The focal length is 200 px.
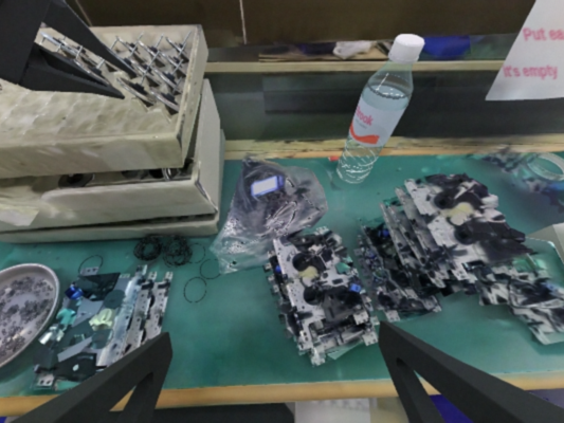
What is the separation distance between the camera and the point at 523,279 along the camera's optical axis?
24.0cm

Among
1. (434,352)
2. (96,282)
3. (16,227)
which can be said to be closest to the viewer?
(434,352)

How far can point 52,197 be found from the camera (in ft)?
0.76

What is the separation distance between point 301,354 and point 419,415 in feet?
0.70

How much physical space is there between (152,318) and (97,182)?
191 mm

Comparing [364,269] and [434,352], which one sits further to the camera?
[364,269]

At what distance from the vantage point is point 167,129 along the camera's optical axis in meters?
0.22

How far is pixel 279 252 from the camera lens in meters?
0.26

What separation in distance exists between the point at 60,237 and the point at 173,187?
246 millimetres

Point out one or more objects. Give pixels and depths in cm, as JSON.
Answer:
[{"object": "clear water bottle", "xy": [387, 103], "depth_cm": 25.7}]

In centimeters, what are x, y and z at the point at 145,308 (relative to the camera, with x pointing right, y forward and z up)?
(-17.6, 26.4, -12.5)

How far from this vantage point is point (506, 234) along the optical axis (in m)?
0.21

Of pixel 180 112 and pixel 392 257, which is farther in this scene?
pixel 392 257

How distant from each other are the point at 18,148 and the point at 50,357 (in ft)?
0.69

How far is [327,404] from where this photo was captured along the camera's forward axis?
28.07 inches

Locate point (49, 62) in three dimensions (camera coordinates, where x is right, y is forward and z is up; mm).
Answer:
(-213, 187, 136)

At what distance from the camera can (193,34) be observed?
0.31 m

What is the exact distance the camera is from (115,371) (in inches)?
2.57
